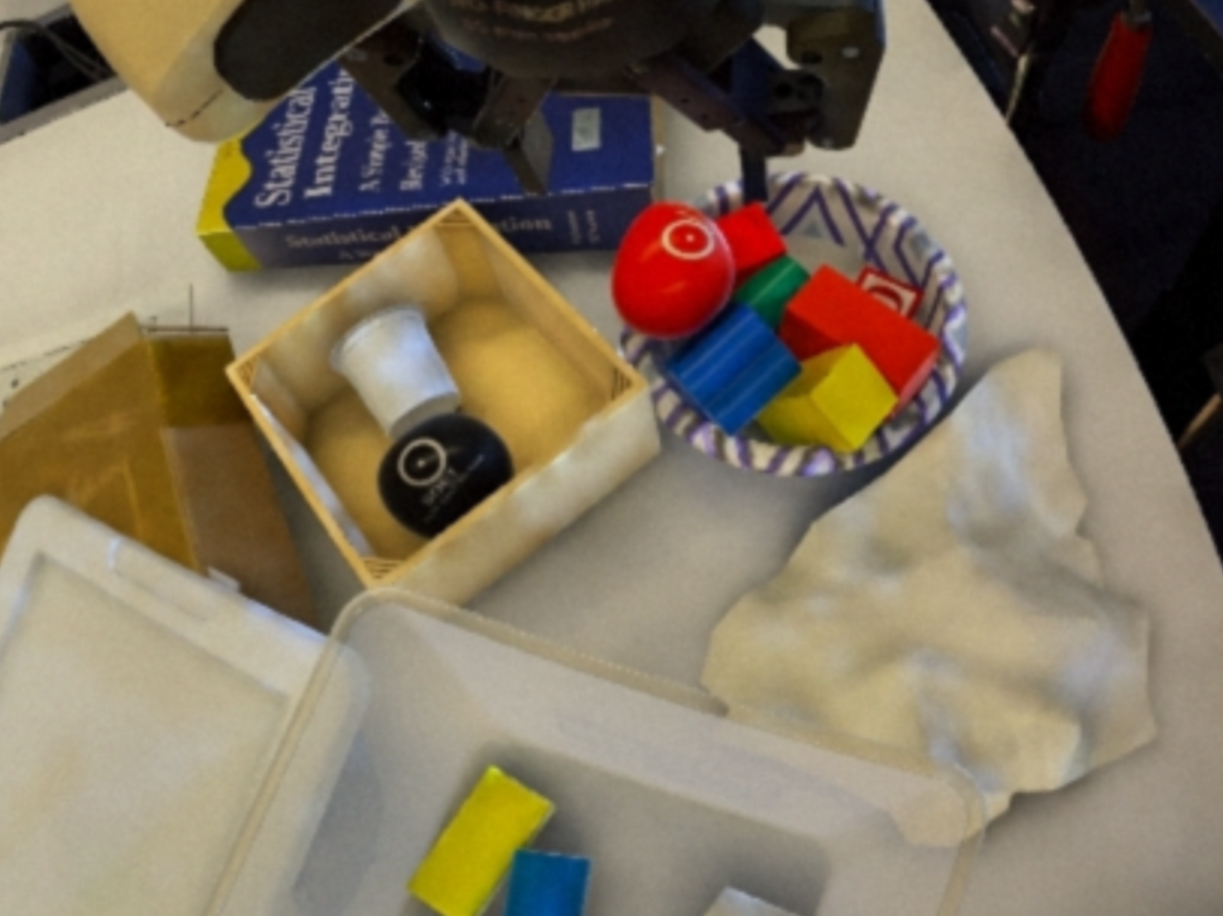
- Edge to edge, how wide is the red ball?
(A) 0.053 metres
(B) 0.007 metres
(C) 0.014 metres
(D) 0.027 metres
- (A) 0.053 metres
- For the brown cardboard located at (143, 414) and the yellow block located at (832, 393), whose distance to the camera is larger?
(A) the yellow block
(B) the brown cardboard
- (B) the brown cardboard
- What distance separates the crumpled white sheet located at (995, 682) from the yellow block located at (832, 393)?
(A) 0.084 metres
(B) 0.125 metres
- (B) 0.125 metres
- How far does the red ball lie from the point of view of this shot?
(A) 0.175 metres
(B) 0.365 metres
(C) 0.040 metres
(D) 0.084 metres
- (B) 0.365 metres
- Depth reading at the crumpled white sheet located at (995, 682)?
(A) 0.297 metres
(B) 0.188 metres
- (A) 0.297 metres
